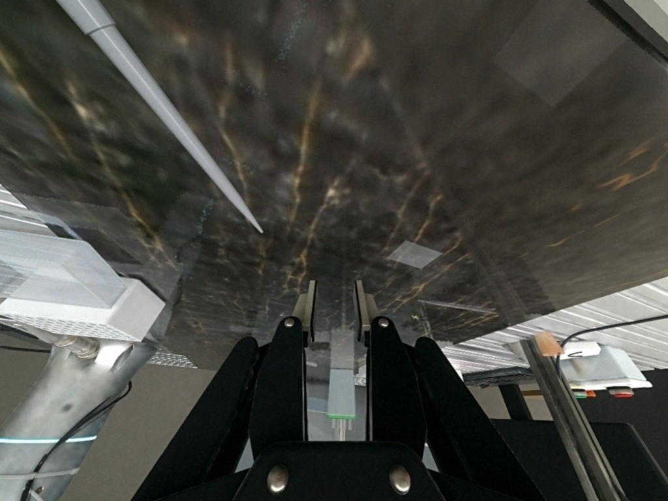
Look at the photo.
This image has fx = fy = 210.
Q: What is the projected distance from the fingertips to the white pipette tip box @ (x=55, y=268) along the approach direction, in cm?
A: The white pipette tip box @ (x=55, y=268): 7.2 centimeters.
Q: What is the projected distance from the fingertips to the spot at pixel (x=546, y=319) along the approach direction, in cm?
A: The spot at pixel (x=546, y=319): 9.9 centimeters.
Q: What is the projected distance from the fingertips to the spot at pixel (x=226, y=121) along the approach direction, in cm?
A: The spot at pixel (x=226, y=121): 2.9 centimeters.
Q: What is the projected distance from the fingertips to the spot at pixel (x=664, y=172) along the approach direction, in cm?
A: The spot at pixel (x=664, y=172): 2.6 centimeters.
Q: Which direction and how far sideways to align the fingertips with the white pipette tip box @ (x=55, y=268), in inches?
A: Approximately 12.2 inches to the left.
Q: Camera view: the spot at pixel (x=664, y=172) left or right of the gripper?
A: Going by the photo, right.
